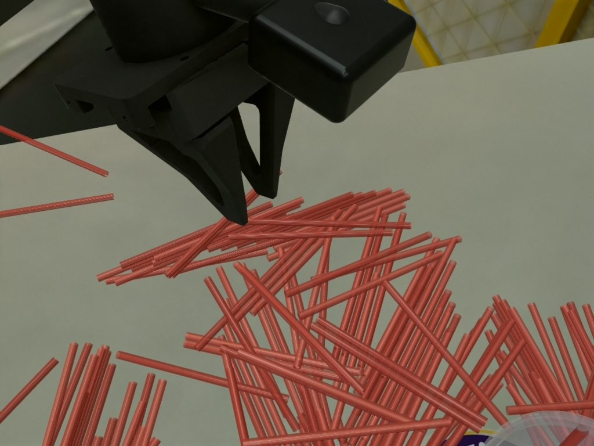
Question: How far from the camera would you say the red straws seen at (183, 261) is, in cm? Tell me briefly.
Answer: Around 41.4 centimetres.

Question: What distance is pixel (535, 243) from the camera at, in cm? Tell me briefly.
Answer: The camera is 46.6 centimetres from pixel (535, 243).

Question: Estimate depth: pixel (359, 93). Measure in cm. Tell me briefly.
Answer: Close to 18.4 centimetres.

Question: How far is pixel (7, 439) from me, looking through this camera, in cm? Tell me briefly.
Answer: 37.4 centimetres, roughly.

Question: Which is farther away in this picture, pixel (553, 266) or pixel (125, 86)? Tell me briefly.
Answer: Pixel (553, 266), I'd say.

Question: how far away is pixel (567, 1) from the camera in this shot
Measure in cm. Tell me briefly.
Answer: Its depth is about 107.9 centimetres.

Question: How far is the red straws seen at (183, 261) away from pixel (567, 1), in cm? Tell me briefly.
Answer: Looks like 99.4 centimetres.

